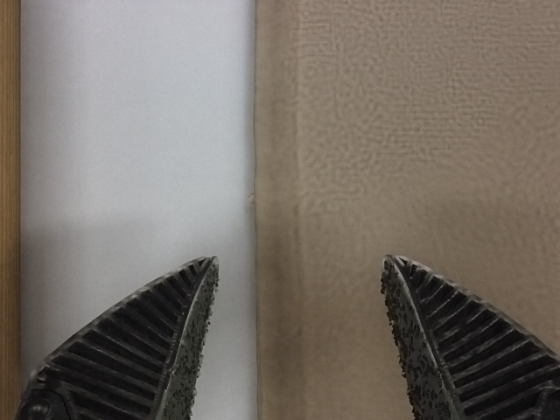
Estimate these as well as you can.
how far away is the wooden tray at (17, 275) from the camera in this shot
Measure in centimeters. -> About 18.2 cm
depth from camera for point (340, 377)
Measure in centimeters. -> About 18.1 cm
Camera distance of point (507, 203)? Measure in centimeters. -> About 19.2 cm
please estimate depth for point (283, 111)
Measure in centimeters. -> About 19.2 cm
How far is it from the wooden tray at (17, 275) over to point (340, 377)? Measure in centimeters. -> About 10.2 cm
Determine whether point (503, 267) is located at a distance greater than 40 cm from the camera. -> Nope
